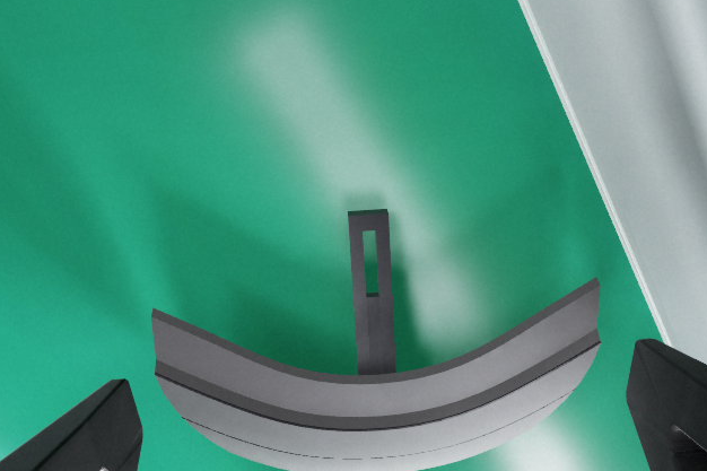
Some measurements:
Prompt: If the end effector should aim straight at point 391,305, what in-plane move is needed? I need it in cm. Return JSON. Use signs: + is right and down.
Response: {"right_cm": 0.3, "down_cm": -1.1}

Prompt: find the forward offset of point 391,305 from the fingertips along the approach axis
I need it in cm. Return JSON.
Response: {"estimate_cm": 1.0}

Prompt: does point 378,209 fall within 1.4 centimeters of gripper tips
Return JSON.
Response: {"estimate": false}

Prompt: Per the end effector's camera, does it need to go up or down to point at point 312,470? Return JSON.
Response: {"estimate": "down"}

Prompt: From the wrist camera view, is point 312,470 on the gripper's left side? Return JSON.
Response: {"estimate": true}

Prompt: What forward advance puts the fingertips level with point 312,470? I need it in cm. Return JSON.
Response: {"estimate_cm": 1.0}

